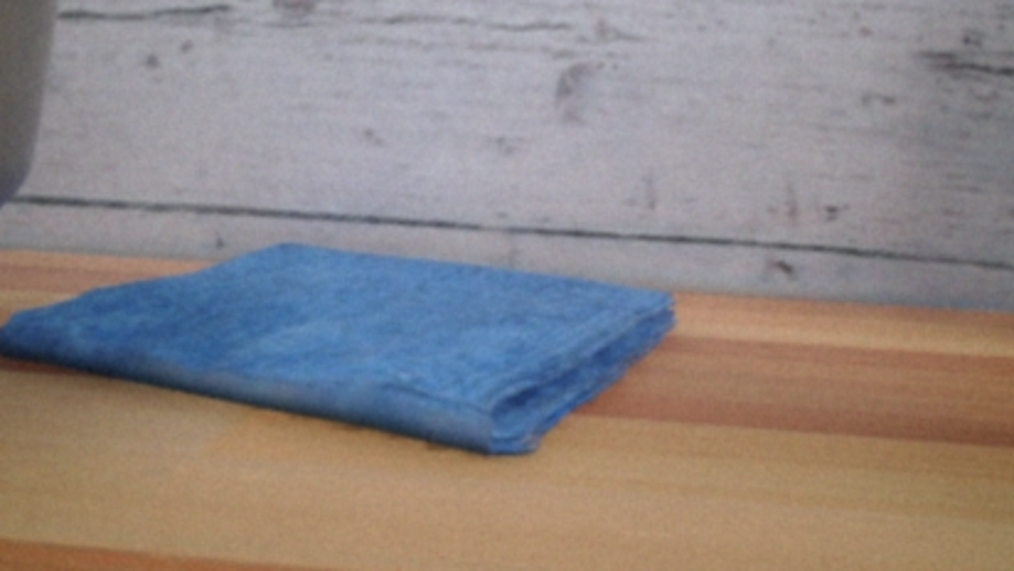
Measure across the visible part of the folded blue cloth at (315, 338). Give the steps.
Real span ≈ 10.8 cm
Endpoints: (54, 305), (622, 378)
Span in pixels = √((622 − 54)² + (378 − 305)²) = 573 px
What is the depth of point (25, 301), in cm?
22.6
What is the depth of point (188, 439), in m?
0.145
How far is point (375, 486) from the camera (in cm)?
13.2
